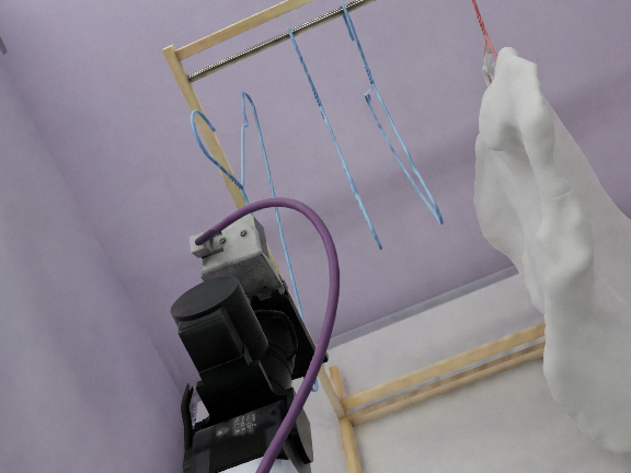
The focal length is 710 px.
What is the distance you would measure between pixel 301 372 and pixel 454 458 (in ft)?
1.25

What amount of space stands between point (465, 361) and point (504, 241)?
0.18 m

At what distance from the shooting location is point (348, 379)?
3.912ft

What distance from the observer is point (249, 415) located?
487mm

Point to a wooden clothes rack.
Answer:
(335, 379)

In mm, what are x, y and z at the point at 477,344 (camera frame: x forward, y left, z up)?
(1144, -256, -171)

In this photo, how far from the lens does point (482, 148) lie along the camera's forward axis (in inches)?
39.14

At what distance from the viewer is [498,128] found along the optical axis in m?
0.79

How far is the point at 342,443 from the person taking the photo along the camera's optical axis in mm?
1051

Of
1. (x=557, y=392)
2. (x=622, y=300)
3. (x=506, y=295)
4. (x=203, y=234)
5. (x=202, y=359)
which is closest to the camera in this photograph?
(x=202, y=359)

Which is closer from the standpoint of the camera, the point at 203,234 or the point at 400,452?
the point at 203,234

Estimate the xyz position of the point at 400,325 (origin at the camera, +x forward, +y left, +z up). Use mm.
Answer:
(1281, -151, -160)

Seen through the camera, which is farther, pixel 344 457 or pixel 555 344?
pixel 344 457

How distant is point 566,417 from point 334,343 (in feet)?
1.57

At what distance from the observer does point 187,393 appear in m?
0.52

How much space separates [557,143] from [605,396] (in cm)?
31.0

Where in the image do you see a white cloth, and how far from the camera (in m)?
(623,343), 0.786 m

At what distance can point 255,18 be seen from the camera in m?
0.85

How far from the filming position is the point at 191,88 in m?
0.87

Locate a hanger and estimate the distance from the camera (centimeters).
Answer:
[439, 217], 75.1 centimeters
